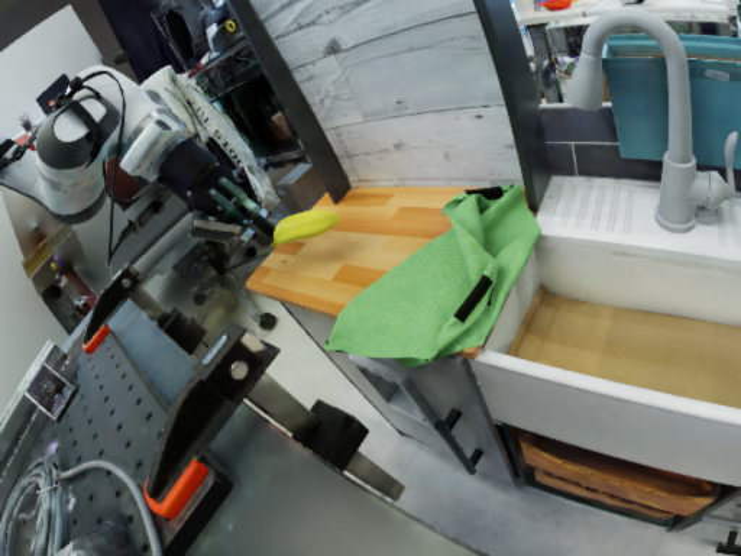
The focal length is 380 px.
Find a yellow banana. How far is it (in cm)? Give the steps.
Position in the image: (314, 228)
Edge pixels: (273, 233), (338, 217)
Apparent size = √((338 - 273)² + (233 - 217)²) = 67 px
Physical size ≈ 8.5 cm
Distance = focal length × physical size / apparent size = 380 × 8.5 / 67 = 48.2 cm
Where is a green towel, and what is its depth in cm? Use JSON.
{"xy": [501, 232], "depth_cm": 41.1}
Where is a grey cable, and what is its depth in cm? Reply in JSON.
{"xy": [141, 501], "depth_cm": 15.2}
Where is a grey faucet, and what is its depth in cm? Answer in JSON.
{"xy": [680, 146], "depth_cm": 24.8}
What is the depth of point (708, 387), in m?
0.256
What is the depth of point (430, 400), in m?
0.498
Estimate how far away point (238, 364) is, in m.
0.171
